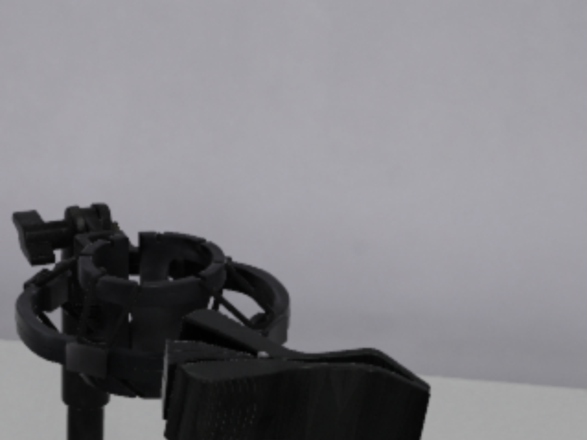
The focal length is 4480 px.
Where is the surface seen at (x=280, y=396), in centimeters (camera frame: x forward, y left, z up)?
(136.0, 0.4, -5.4)

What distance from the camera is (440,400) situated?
1951mm

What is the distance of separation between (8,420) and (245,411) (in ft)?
1.900

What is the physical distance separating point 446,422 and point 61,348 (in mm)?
421

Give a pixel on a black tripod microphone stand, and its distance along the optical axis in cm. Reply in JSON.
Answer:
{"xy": [98, 328], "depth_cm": 158.9}

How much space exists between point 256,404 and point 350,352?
34 millimetres

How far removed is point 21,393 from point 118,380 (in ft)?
1.351

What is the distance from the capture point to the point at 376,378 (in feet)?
4.452

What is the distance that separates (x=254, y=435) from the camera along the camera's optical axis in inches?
53.57

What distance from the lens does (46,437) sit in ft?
6.263

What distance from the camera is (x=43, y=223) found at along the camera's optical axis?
1.637 m

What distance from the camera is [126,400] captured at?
6.371 ft

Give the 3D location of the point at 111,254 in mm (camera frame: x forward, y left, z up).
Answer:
(1579, 64, -12)

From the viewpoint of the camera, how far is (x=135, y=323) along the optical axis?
1546 millimetres

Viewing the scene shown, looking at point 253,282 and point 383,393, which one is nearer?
point 383,393

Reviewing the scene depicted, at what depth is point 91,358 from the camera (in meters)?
1.531
